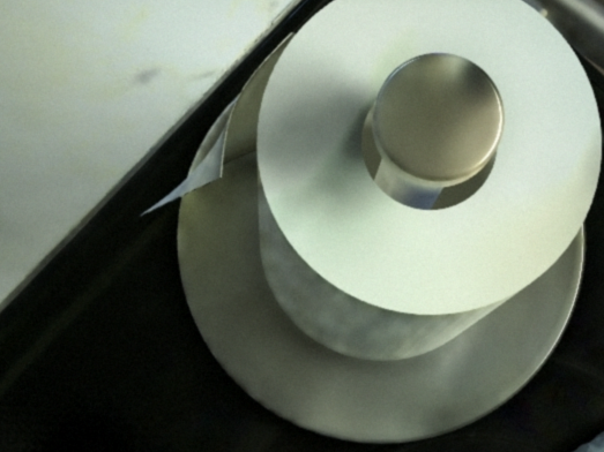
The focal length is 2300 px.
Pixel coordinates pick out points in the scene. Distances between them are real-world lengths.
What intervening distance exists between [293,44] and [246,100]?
0.204 feet

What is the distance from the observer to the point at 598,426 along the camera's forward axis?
37.90 inches

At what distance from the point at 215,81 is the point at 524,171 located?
320 millimetres

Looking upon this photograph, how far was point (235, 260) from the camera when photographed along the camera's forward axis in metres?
0.951

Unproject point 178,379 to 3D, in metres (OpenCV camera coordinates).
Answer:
(-0.052, 0.064, 0.962)

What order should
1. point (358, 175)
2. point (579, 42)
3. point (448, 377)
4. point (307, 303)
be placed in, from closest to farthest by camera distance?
point (358, 175) → point (307, 303) → point (448, 377) → point (579, 42)

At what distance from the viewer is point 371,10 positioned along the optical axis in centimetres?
67.9

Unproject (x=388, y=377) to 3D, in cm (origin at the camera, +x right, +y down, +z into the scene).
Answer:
(3.6, 6.2, 94.7)

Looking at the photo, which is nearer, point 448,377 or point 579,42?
point 448,377

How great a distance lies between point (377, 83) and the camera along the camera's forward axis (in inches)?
26.64

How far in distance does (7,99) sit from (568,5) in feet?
0.863

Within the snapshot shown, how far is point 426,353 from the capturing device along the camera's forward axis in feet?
3.110

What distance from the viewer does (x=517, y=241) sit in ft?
2.206

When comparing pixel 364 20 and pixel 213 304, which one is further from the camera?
pixel 213 304

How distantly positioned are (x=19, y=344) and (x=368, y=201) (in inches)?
12.82

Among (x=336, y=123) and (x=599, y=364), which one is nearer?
(x=336, y=123)

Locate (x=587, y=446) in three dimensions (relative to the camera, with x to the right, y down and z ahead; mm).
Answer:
(117, 90, 942)

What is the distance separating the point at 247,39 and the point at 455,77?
13.86 inches

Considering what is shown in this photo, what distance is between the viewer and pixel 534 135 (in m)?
0.676

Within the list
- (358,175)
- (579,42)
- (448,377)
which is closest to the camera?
(358,175)

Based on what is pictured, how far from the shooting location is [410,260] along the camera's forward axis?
671mm

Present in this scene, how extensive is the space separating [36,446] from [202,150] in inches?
5.58

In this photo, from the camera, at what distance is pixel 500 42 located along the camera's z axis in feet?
2.227
